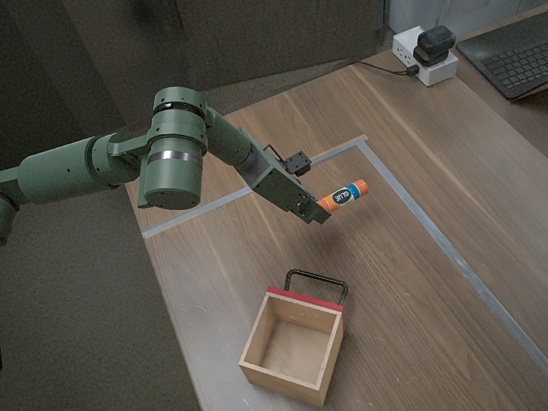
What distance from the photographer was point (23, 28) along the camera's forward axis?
1873 millimetres

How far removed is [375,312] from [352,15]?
1796 millimetres

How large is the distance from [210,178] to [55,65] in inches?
55.19

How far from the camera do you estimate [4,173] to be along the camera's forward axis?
0.607 metres

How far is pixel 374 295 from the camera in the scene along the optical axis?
31.21 inches

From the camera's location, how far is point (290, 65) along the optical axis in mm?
2331

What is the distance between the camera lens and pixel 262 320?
2.335 ft

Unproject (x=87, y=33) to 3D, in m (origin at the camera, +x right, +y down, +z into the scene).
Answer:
(-0.734, -0.678, 1.936)

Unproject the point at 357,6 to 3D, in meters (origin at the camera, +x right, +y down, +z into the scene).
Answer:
(0.373, -0.894, 2.206)

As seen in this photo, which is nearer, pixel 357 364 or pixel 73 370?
pixel 357 364

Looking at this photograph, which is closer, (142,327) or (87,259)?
(142,327)

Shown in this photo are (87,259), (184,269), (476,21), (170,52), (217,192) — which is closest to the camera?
(184,269)

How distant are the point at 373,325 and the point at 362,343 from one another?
3.4 cm

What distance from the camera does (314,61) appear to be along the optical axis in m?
2.351

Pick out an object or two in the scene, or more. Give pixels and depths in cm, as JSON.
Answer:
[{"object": "black laptop", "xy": [504, 61], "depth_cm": 112.6}, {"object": "orange glue stick", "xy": [362, 190], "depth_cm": 82.1}, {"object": "black power adapter", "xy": [442, 43], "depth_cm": 97.7}, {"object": "drawer", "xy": [306, 358], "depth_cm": 74.6}]

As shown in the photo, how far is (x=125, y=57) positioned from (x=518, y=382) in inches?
74.32

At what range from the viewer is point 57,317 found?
183.6 centimetres

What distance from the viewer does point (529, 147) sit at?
92.4 centimetres
